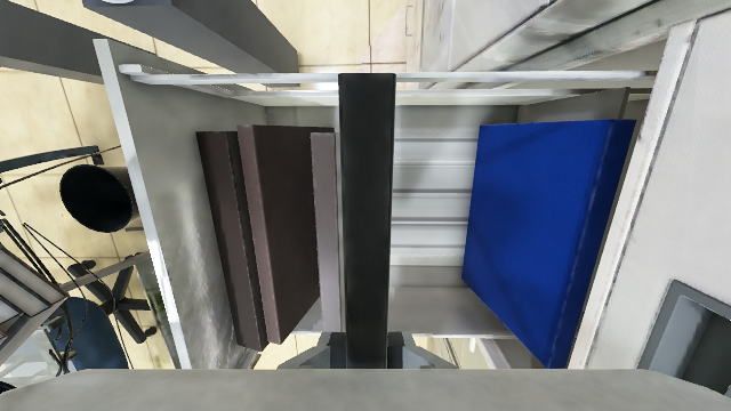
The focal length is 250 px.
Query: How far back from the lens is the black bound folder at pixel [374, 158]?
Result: 7.3 centimetres.
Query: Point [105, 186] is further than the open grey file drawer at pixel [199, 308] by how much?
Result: 83.1 centimetres.
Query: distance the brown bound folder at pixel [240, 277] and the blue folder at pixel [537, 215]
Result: 41.1 centimetres.
